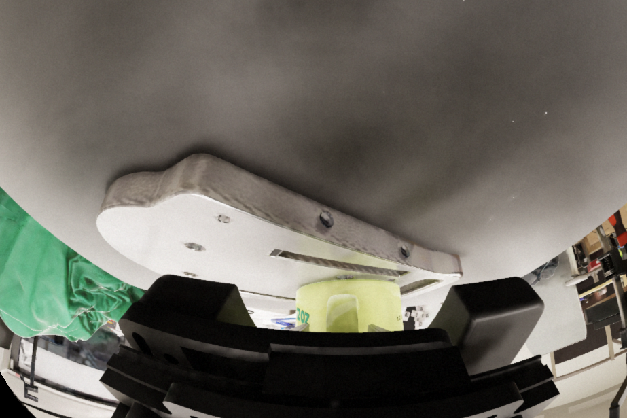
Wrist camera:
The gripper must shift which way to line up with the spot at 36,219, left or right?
left
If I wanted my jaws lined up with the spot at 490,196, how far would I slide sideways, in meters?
0.087 meters right
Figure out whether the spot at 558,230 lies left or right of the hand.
right
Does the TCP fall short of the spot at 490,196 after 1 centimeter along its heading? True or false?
true
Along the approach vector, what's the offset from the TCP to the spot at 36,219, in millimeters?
34 millimeters
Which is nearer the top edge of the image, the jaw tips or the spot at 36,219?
the spot at 36,219
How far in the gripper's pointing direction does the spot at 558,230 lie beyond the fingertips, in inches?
2.5 inches
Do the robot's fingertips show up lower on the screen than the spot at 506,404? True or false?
false
